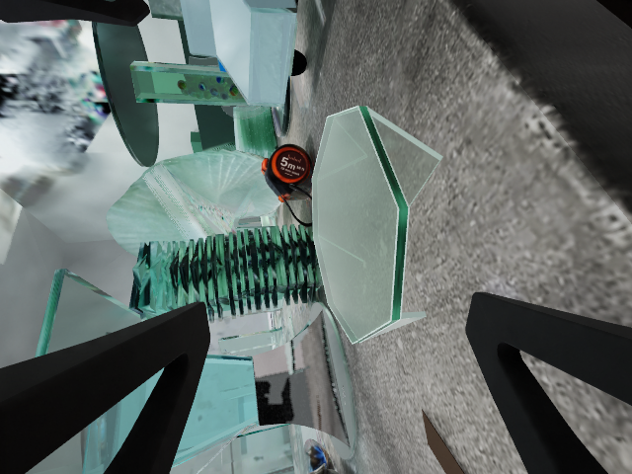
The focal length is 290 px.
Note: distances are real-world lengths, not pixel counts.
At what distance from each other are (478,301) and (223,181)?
0.520 m

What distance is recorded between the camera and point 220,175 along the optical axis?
52.1 cm

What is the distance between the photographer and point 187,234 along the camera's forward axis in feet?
1.750

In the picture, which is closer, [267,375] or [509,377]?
[509,377]

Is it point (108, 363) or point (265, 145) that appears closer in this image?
point (108, 363)

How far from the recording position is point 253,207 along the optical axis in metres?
0.686

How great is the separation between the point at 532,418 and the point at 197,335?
0.081 m

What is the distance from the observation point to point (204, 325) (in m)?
0.084

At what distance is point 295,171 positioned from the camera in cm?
38.5

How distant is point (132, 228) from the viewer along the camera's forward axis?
516 millimetres

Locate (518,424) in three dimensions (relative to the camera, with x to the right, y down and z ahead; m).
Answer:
(0.045, 0.042, 0.065)

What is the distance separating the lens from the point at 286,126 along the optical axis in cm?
55.2

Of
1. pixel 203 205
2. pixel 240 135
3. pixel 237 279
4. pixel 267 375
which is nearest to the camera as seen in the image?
pixel 267 375

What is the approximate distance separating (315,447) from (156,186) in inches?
19.74

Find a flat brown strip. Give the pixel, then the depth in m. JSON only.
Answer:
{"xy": [446, 462], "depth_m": 0.168}

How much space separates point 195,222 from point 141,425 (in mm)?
496

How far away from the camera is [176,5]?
14.96 inches

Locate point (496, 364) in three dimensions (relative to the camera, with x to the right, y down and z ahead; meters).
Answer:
(0.045, 0.032, 0.073)
